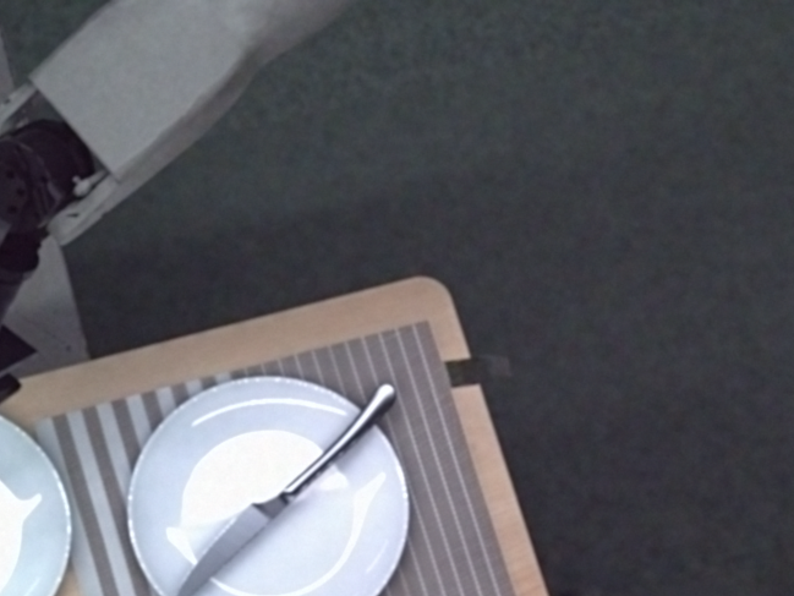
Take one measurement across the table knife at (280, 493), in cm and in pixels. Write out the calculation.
Real size ≈ 21.3 cm
Opposite edges: (179, 587), (394, 389)
Size in pixels = sqrt((394 - 179)^2 + (587 - 389)^2) = 292 px
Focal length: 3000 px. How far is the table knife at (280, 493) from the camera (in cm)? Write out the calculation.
Depth = focal length * real size / size in pixels = 3000 * 21.3 / 292 = 218.8 cm
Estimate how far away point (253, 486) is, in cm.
217.1
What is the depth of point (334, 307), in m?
2.23
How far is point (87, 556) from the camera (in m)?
2.15
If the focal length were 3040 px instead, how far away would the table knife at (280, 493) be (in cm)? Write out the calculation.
Depth = focal length * real size / size in pixels = 3040 * 21.3 / 292 = 221.8 cm
